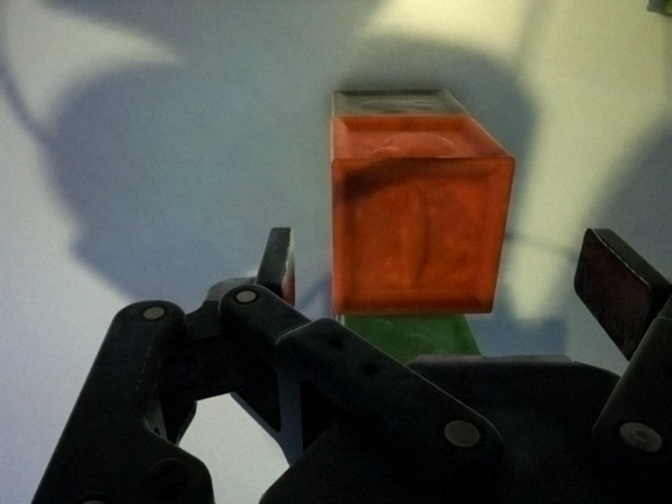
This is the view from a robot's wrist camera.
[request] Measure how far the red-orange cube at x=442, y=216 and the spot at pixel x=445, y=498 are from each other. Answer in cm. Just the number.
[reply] 10.3
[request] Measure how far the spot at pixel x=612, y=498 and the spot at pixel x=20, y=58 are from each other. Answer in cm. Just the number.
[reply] 27.4
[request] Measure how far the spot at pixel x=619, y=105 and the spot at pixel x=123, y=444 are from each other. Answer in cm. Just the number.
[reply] 26.1
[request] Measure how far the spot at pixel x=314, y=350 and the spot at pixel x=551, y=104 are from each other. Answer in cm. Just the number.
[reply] 21.2
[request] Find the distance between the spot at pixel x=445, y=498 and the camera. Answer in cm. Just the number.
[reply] 7.3
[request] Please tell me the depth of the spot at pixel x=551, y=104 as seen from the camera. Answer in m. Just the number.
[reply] 0.253
